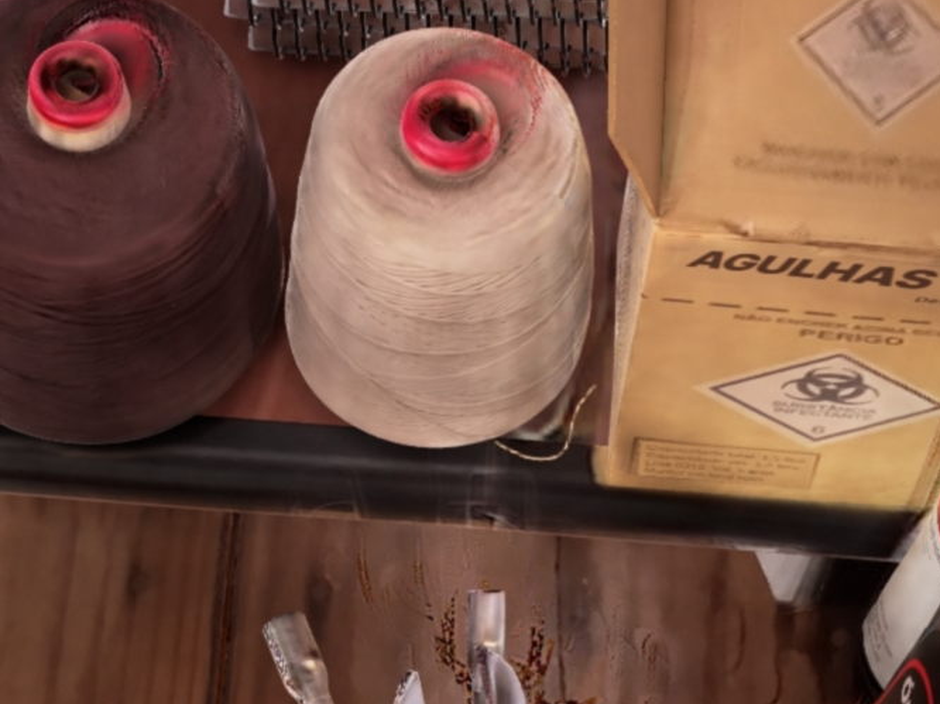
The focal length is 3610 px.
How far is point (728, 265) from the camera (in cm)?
117.1
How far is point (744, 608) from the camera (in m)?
1.41
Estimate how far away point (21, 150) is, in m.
1.23
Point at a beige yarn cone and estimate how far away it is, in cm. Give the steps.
Position in the image: (418, 319)
Edges: (293, 223), (594, 252)
Apparent size = √((594 - 293)² + (252 - 223)²) = 302 px
Actual size ≈ 10.6 cm
Distance from the camera = focal length × actual size / apparent size = 3610 × 10.6 / 302 = 126.7 cm
